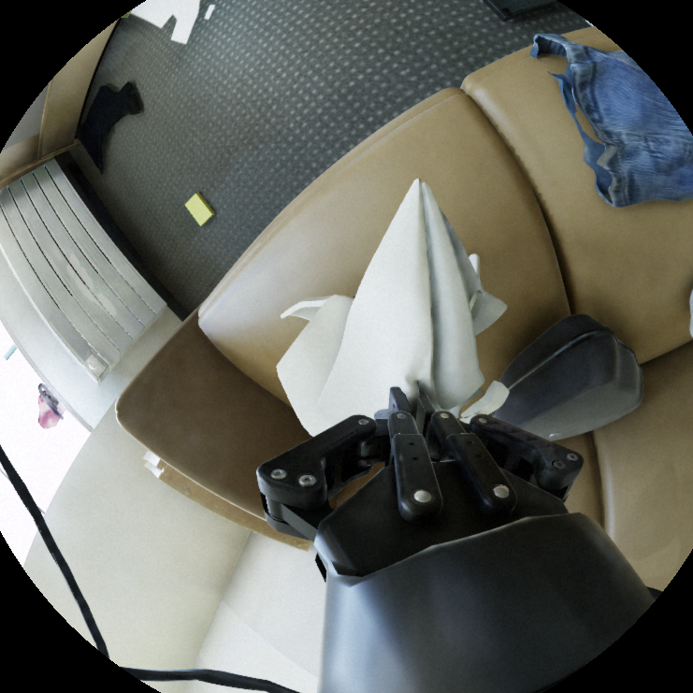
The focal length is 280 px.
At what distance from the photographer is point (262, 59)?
40.5cm

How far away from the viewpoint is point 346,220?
27.1 centimetres

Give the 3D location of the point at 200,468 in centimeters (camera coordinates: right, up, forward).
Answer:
(-27.4, -22.8, 43.1)

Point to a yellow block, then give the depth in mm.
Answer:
[201, 213], 772 mm

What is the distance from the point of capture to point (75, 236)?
26.66 inches

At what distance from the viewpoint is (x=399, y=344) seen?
6.48 inches

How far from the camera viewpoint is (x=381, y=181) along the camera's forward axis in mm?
236

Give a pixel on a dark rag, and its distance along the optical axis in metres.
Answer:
(98, 162), 0.683 metres

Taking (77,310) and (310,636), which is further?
(77,310)

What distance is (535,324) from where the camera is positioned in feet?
0.949

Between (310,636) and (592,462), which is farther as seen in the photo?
(310,636)

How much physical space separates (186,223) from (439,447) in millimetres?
1084

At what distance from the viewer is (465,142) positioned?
18.7 centimetres

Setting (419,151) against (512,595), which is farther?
(419,151)

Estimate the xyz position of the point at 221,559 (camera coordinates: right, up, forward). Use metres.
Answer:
(-0.563, -0.952, 0.879)

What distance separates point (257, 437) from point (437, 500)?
0.550 meters

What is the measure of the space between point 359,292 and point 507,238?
0.174 m

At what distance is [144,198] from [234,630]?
1795mm

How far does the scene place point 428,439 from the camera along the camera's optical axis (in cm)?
12.6

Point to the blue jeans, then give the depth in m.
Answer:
[613, 175], 0.116 m
